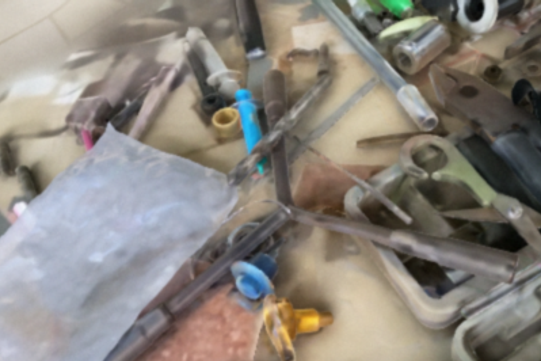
Operator: Give your best guess for how wide the silver socket @ 419,42 is.
Robot: ~2.4 centimeters
Operator: I'd like the real length of the silver socket @ 419,42, please.
Robot: ~4.6 centimeters
Operator: Estimate the distance from the camera to the silver socket @ 419,42.
Robot: ~36.6 centimeters
Operator: How far off is the blue plastic valve @ 250,272 from the silver socket @ 419,42?
Robot: ~21.4 centimeters
Operator: Which is closer: the blue plastic valve, the long metal bar @ 423,116?
Robot: the blue plastic valve
